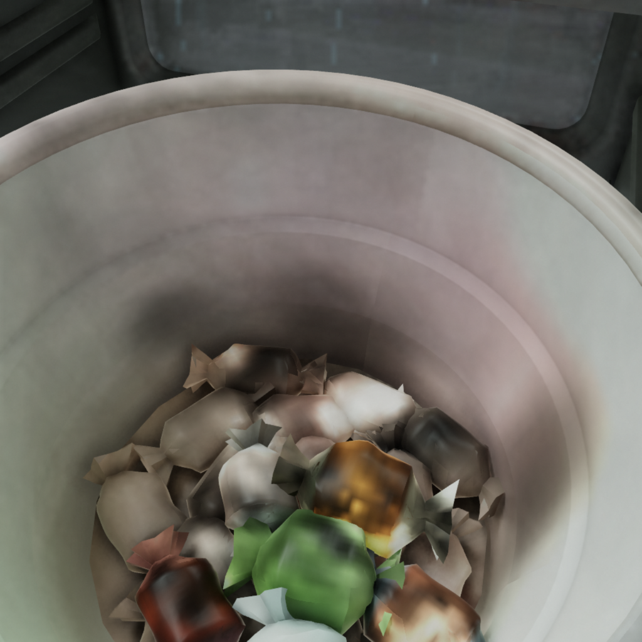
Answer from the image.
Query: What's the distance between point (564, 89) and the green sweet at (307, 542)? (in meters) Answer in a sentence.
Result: The estimated distance from the green sweet at (307, 542) to point (564, 89) is 0.327 m.
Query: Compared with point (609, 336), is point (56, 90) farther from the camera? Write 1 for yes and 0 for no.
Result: 1
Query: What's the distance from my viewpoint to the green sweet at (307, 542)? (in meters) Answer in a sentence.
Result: The image puts the green sweet at (307, 542) at a depth of 0.077 m.
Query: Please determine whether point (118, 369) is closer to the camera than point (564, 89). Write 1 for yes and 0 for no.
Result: 1
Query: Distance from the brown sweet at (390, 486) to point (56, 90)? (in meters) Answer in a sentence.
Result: Going straight from point (56, 90) to the brown sweet at (390, 486) covers 0.350 m.
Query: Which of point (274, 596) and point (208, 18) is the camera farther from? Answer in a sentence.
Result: Between point (274, 596) and point (208, 18), the one lying at greater depth is point (208, 18).
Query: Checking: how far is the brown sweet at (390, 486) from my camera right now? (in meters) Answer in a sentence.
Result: In camera coordinates, the brown sweet at (390, 486) has a depth of 0.081 m.
